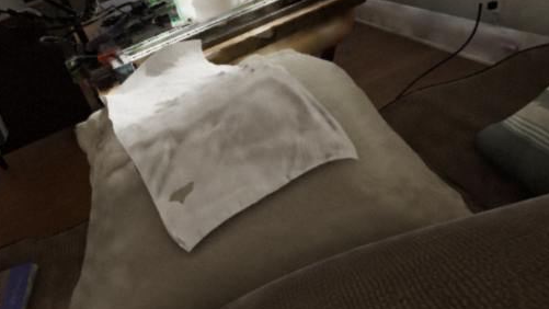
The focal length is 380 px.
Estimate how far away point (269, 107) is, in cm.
38.5
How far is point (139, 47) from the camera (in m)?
0.810
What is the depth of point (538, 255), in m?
0.182
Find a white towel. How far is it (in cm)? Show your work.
Position in the image: (270, 139)
Opposite edges: (138, 170), (299, 81)
Apparent size = √((299 − 138)² + (170 − 81)²) = 184 px
Actual size ≈ 19.2 cm
Depth = focal length × actual size ÷ apparent size = 380 × 19.2 ÷ 184 = 39.7 cm
